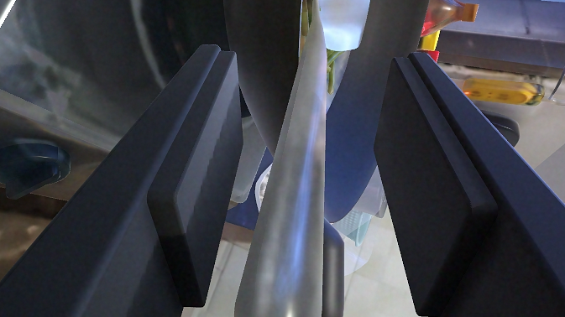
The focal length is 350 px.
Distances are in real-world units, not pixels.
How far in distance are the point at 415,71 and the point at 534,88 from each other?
92.9 centimetres

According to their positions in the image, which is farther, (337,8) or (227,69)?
(337,8)

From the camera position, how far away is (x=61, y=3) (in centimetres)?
17.9

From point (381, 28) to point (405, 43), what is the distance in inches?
1.41

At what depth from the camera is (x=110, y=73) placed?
21.2 cm

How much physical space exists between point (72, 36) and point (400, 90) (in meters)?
0.19

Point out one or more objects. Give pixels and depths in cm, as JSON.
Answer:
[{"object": "steel spatula", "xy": [293, 295], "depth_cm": 3.3}]

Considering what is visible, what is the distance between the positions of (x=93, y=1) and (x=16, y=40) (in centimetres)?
4.6

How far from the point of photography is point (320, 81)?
0.291 ft

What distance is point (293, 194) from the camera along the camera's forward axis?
0.144 ft

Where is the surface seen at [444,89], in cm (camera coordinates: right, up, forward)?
(2.6, 1.1, 5.4)

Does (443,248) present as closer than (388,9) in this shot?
Yes

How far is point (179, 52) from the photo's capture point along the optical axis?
0.25 metres

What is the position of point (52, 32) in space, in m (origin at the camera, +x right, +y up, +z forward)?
(-0.115, 0.063, 0.178)

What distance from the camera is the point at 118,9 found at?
20.7cm

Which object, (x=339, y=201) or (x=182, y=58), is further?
(x=339, y=201)

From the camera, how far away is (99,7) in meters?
0.20

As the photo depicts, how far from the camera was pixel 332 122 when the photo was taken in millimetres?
379
